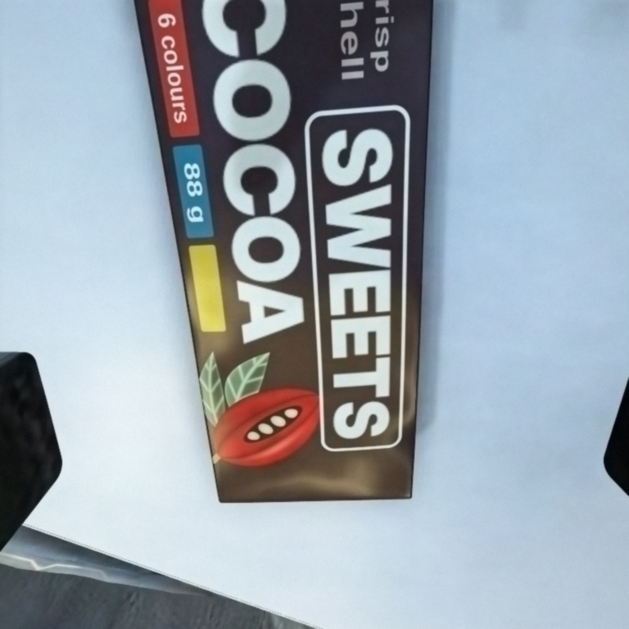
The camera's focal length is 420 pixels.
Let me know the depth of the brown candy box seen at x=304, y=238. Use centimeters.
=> The brown candy box seen at x=304, y=238 sits about 10.5 centimeters away.
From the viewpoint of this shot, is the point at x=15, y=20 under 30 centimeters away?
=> Yes
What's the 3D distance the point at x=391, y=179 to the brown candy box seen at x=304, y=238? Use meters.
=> Around 0.026 meters, point to point.
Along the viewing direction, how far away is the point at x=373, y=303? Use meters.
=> That's 0.112 meters.
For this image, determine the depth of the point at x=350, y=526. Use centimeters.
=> It's 16.9 centimeters away.
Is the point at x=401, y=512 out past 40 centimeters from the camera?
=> No
